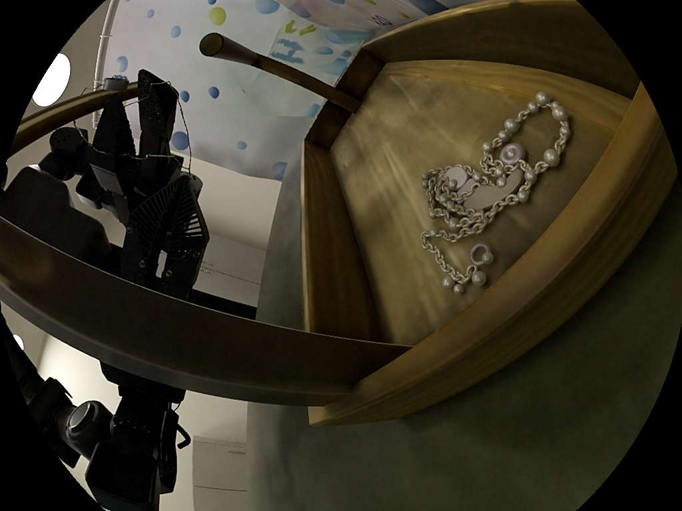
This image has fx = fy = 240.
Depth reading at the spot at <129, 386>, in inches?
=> The camera is 4.6 inches from the spot at <129, 386>.
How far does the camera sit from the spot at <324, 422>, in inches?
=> Looks like 2.3 inches.
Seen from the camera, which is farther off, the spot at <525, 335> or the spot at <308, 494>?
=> The spot at <308, 494> is further away.
